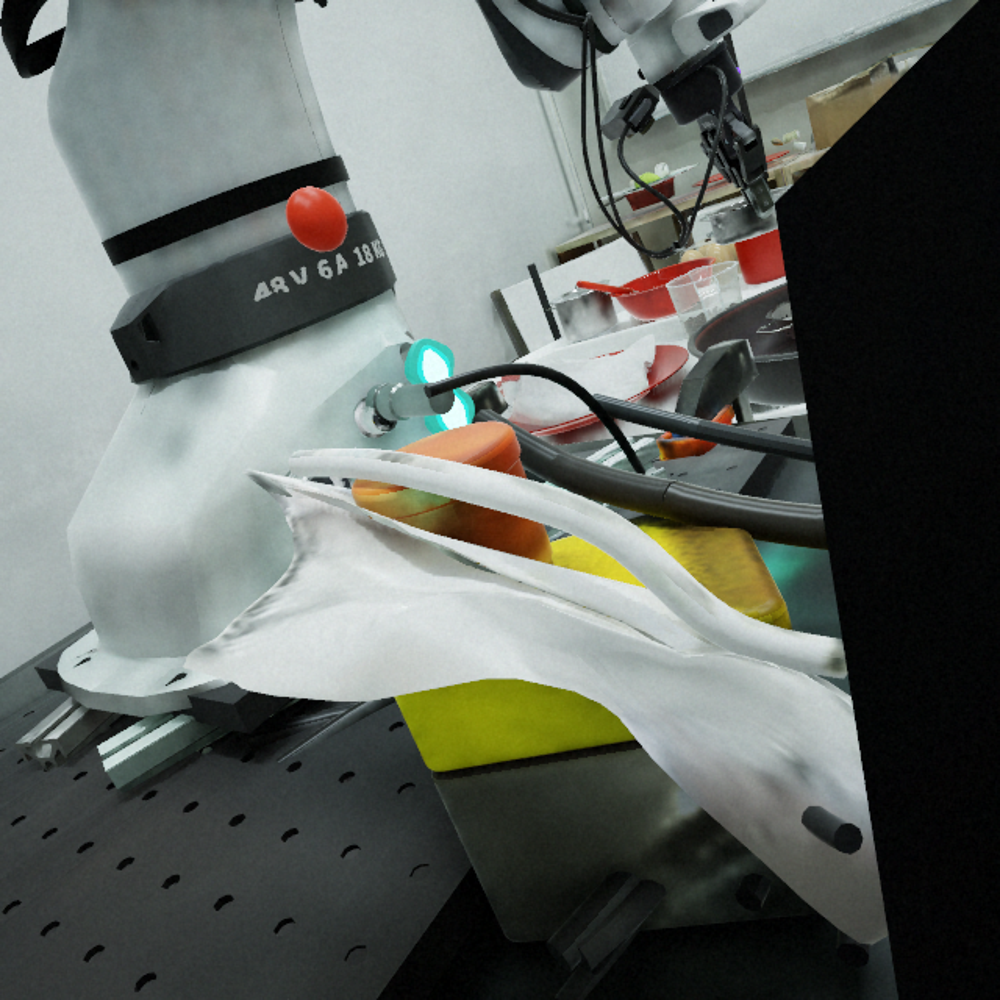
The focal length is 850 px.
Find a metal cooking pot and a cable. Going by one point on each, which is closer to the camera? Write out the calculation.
Metal cooking pot: pixel (596, 316), depth ≈ 132.3 cm
Cable: pixel (710, 430), depth ≈ 26.4 cm
Depths: 26.4 < 132.3
Closer to the camera: cable
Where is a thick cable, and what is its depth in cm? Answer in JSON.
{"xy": [644, 500], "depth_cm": 21.0}
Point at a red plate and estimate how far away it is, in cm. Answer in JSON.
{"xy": [661, 366], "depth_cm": 94.0}
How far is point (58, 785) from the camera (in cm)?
32.9
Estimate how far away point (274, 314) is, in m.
0.340
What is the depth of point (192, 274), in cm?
33.9
